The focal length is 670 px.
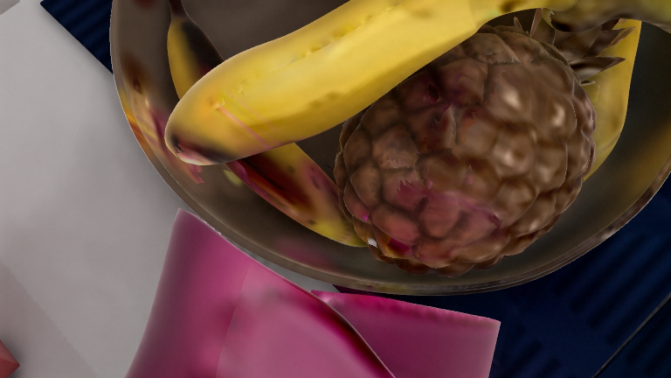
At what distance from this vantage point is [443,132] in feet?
0.844

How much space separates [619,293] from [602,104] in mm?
92

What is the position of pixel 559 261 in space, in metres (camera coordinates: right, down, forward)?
(0.095, 0.031, 0.284)

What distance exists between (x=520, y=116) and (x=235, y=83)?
11.0 centimetres

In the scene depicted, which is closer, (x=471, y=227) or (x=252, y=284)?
(x=252, y=284)

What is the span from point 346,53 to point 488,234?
8.9 centimetres

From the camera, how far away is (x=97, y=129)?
37.4cm

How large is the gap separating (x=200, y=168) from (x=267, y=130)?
3.78 inches

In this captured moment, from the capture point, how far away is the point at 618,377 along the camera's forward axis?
0.313 m

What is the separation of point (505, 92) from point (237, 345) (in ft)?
0.610

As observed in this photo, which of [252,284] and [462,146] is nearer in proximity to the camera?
[252,284]

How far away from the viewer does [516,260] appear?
1.021ft

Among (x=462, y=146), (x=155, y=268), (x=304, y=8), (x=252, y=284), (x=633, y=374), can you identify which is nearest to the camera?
(x=252, y=284)

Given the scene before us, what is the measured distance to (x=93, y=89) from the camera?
38.4 cm

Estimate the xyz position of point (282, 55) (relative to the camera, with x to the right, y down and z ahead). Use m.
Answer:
(-0.020, -0.050, 0.251)

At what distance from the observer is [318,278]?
28.6cm

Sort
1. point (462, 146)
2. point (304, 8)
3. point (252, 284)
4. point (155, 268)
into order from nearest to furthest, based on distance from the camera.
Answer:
point (252, 284) < point (462, 146) < point (155, 268) < point (304, 8)

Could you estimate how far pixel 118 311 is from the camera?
13.23 inches

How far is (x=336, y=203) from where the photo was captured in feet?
1.015

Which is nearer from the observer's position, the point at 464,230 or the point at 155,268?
the point at 464,230

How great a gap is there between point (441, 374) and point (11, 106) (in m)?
0.328

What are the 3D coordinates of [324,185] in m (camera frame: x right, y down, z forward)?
(-0.005, -0.001, 0.311)

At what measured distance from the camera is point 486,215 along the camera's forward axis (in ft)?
0.841
